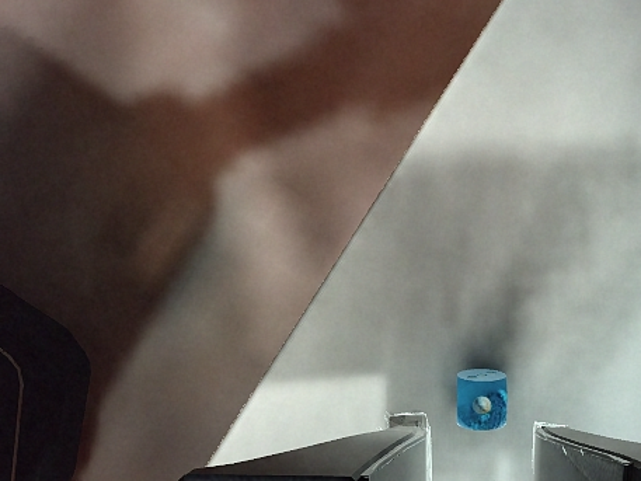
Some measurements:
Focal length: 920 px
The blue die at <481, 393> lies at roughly 22.7 centimeters from the camera.
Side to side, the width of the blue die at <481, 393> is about 1.2 centimeters.
